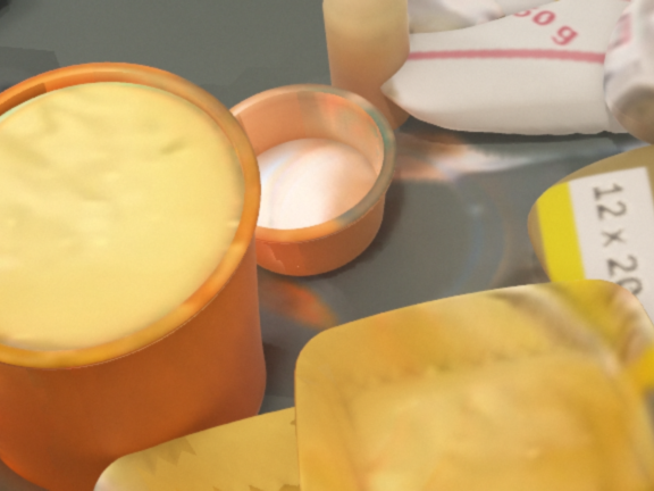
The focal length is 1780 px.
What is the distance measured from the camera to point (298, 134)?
1.17 metres

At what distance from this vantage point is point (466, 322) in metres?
1.00

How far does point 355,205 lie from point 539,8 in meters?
0.20

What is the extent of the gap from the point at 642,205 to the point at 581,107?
0.375 ft

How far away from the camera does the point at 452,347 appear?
3.280ft

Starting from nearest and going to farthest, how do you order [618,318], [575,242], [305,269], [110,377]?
[110,377] < [618,318] < [575,242] < [305,269]

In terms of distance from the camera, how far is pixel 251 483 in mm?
1005

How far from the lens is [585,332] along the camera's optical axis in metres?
1.00

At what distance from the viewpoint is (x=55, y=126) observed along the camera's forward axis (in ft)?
3.24

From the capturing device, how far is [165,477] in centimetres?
99.9

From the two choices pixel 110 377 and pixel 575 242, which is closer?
pixel 110 377

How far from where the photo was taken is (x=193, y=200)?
0.95 metres

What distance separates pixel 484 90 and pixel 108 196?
29.7cm

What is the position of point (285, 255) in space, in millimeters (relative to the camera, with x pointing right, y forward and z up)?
(-26, 1104, -6)

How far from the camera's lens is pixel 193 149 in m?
0.97

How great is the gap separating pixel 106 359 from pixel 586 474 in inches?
10.47

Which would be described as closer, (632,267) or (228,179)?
(228,179)

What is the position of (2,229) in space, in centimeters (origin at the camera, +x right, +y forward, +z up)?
(-17.2, 95.0, 0.9)

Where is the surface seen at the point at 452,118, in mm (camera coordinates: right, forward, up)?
(81, 1151, 82)

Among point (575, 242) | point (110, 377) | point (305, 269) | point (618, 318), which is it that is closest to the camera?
point (110, 377)

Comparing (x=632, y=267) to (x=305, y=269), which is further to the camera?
(x=305, y=269)

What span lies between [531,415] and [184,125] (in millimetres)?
249

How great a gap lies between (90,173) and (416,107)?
0.867ft
